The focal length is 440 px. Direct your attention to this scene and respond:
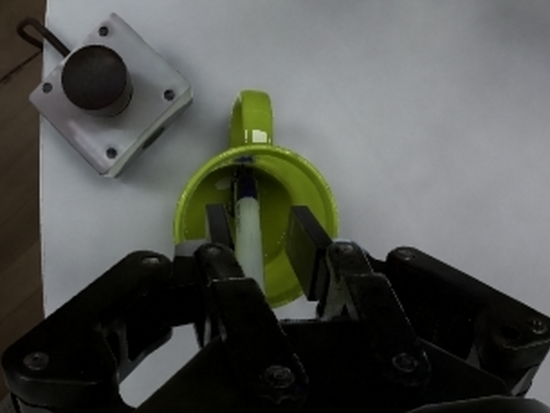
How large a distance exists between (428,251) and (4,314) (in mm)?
1021

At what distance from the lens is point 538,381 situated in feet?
1.288

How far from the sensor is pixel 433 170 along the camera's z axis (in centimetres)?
34.7

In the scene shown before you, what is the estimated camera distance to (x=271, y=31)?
0.313m

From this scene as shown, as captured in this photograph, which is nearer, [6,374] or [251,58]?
[6,374]

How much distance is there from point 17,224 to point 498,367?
3.533 feet

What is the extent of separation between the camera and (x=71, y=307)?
9.1cm

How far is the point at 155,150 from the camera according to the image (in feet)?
0.983

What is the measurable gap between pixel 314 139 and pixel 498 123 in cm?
18.1

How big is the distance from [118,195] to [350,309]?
0.767 ft

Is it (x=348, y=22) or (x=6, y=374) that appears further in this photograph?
(x=348, y=22)

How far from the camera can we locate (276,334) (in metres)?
0.086

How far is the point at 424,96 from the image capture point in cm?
34.3

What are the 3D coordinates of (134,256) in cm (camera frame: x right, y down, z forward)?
(-3.9, 1.5, 11.7)

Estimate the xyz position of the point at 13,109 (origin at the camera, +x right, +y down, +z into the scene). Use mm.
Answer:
(-633, -236, 913)

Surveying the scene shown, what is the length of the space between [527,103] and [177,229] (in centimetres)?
34.9

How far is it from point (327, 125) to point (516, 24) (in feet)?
0.776

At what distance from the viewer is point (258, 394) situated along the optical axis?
0.071 meters

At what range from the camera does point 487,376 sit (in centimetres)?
8.6

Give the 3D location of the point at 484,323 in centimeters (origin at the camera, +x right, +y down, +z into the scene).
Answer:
(5.5, 3.0, 10.3)
